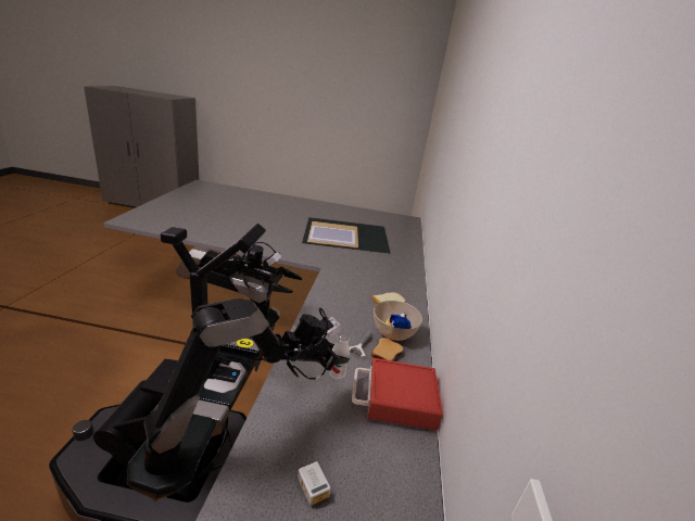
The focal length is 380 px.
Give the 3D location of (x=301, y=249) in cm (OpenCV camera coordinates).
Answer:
(-25.8, -6.4, 212.3)

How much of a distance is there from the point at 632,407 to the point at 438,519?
71.2 centimetres

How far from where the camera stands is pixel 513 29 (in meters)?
1.109

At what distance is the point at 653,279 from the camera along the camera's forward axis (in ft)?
1.210

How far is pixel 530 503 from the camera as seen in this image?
499 mm

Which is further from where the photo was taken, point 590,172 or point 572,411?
point 590,172

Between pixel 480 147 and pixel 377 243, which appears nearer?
pixel 480 147

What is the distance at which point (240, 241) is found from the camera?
3.166 feet

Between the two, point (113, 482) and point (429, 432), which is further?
point (113, 482)

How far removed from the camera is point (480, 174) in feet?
3.900

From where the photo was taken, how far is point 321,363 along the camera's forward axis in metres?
1.054

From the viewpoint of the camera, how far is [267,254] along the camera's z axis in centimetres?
201.1

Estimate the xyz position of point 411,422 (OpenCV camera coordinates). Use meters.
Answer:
(0.186, 0.475, 1.111)

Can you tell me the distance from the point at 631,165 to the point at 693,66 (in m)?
0.104

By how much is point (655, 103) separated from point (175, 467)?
1.146 metres

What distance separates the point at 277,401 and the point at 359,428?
0.853 ft

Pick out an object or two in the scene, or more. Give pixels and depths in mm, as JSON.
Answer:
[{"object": "dark mat", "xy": [368, 239], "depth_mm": 2368}, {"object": "small white box", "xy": [308, 481], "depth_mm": 901}, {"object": "red drawer", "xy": [420, 392], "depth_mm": 1154}, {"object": "beige bowl", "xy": [381, 318], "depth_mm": 1563}, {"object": "brown toast slice", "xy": [383, 352], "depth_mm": 1383}]

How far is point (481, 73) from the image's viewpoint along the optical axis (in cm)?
148.8
